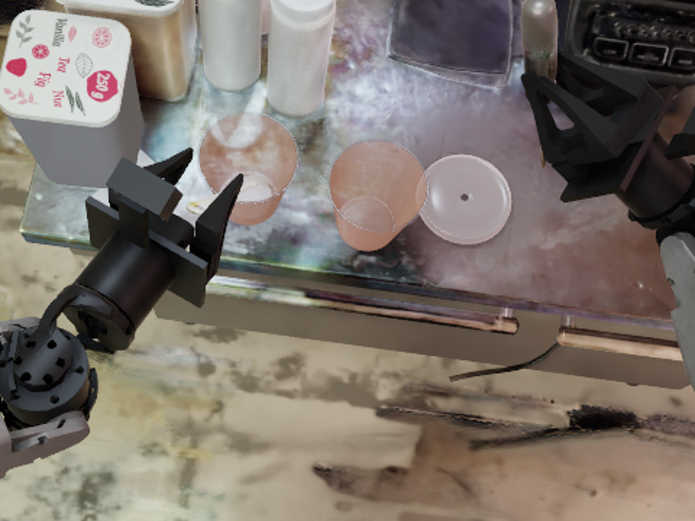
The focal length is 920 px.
**Question:** Now find how far pixel (x=684, y=55) is from the white bottle at (x=232, y=71).
**Answer:** 17.8 inches

**Question:** closest to cam between the screwdriver at (x=539, y=60) and pixel (x=584, y=29)?
**Answer:** the screwdriver at (x=539, y=60)

**Question:** Depth of the white lid at (x=479, y=183) from the viewer?
**Answer:** 37.8 inches

**Question:** what is distance of the white bottle at (x=232, y=71) to the camera
**Answer:** 36.7 inches

**Question:** depth from camera for the translucent orange cup at (x=371, y=181)
**Answer:** 36.5 inches

**Question:** Which is more close to camera, pixel (x=96, y=226) or pixel (x=684, y=55)?
**Answer:** pixel (x=96, y=226)

